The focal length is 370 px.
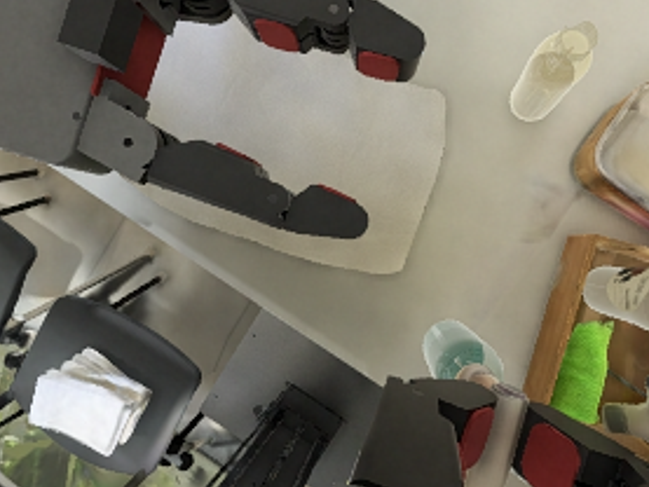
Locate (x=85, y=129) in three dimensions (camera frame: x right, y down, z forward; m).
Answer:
(-0.141, -0.071, 0.263)

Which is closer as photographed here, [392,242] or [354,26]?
[354,26]

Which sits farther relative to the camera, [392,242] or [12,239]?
[12,239]

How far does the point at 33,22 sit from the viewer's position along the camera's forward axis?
26.2cm

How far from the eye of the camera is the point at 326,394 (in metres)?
0.981

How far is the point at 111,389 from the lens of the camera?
106.7cm

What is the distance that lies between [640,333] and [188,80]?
2.217ft

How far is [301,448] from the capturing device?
909mm

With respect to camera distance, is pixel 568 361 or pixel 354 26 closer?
pixel 354 26

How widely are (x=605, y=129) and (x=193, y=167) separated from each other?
16.27 inches

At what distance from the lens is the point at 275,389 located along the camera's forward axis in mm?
1018

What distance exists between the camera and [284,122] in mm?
508

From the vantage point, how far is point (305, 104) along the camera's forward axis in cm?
50.0

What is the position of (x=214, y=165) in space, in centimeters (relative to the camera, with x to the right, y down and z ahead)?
(-6.4, -5.0, 25.5)

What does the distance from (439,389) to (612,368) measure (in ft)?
1.205

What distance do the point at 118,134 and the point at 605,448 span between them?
33.7 cm

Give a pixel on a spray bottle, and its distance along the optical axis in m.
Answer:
[448,361], 0.289 m

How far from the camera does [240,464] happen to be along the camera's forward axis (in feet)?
2.420
